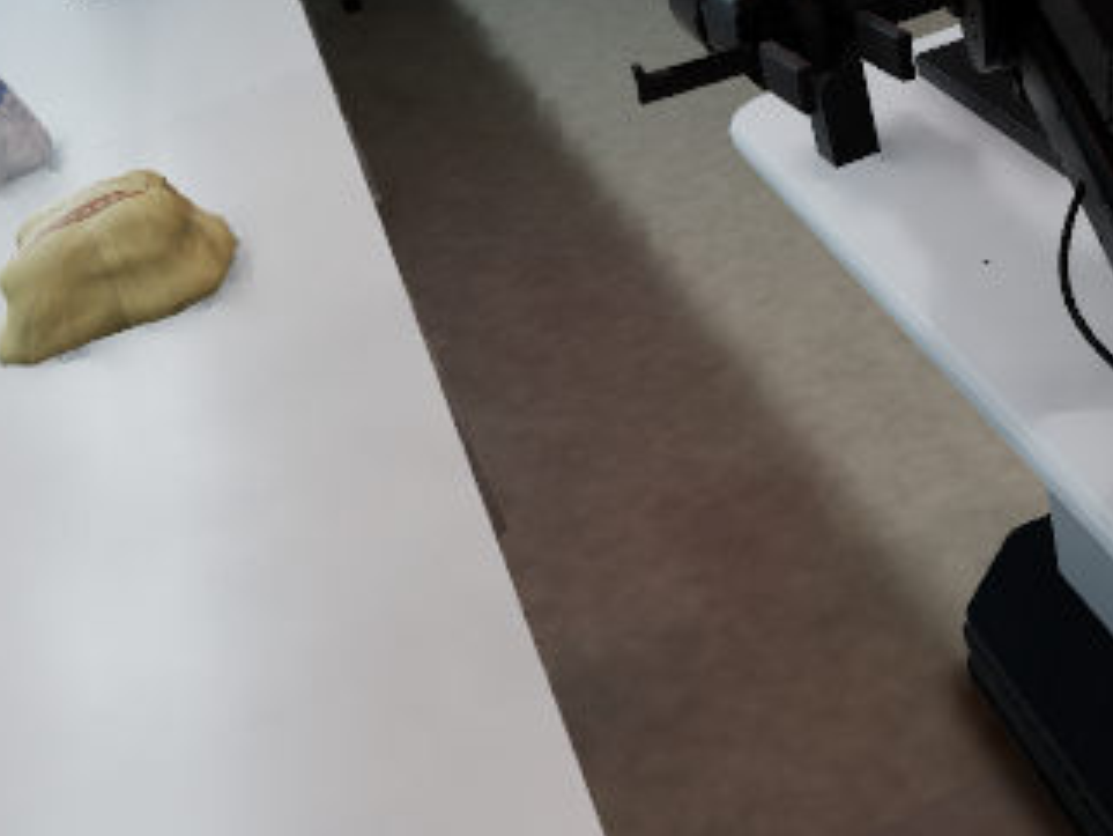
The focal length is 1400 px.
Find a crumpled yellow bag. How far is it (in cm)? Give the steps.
Pixel: (150, 265)
Edge pixels: (3, 295), (221, 217)
Size in pixels = √((221 − 3)² + (295 − 217)²) = 232 px
Physical size ≈ 20.3 cm
Distance from the camera = focal length × physical size / size in pixels = 1400 × 20.3 / 232 = 122.5 cm
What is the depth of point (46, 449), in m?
1.060
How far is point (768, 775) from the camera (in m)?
1.566
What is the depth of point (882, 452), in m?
1.993
